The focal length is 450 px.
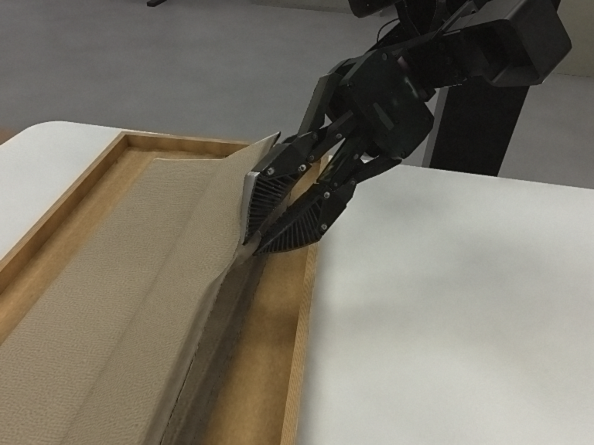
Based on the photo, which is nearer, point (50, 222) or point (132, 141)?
point (50, 222)

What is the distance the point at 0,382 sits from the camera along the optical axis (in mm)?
298

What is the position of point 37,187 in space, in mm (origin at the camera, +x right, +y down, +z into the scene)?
(-290, -39, 507)

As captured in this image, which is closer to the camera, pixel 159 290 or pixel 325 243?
pixel 159 290

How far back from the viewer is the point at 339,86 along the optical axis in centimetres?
33.3

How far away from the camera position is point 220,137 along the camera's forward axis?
2245mm

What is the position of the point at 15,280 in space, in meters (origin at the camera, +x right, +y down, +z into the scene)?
(-0.238, 0.049, 0.382)

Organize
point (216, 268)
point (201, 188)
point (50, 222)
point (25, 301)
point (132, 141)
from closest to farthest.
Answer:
point (216, 268) < point (25, 301) < point (50, 222) < point (201, 188) < point (132, 141)

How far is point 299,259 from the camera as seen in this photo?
16.33 inches

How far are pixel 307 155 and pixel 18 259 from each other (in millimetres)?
263

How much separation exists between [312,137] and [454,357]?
19.8 cm

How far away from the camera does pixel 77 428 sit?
265mm

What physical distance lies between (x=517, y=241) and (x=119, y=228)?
0.392 metres

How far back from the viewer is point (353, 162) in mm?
351

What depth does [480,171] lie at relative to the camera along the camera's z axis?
1.005 m

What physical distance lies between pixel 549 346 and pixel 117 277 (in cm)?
35.1

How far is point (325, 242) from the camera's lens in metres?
0.448
